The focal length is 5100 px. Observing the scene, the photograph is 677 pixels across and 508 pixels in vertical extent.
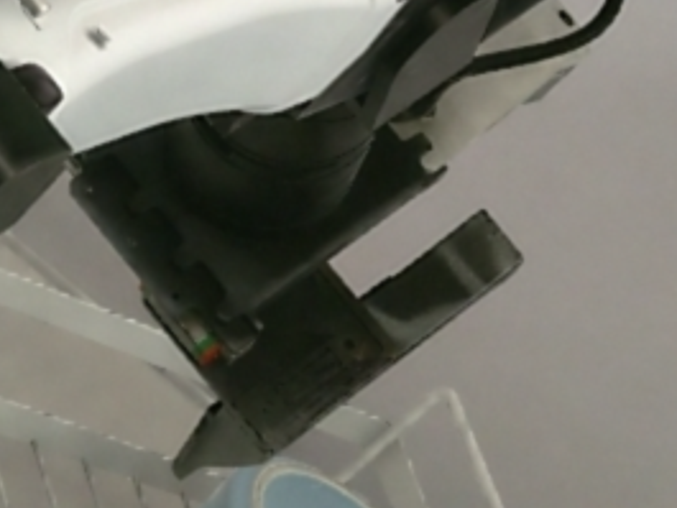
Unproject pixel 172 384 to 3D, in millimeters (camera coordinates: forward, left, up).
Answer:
(2102, 68, -54)

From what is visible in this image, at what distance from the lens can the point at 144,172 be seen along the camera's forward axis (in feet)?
4.766

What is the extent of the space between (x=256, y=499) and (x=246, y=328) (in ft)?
1.134

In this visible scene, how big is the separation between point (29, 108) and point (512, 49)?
34.4cm

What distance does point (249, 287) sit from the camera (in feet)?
4.746

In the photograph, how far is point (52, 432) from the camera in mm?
1893

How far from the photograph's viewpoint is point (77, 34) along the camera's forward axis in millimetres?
1153

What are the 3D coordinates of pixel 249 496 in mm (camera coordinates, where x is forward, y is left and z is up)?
(1788, 31, -85)

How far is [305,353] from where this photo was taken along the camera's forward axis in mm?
1464

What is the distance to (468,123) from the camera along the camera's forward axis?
1.474 metres

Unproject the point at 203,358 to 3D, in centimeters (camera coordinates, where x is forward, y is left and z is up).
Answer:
(145.0, 3.8, -3.0)

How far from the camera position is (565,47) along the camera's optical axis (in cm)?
142.0

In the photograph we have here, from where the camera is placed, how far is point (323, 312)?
1467 mm

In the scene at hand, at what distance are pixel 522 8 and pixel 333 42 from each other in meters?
0.146

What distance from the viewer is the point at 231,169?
141.1cm
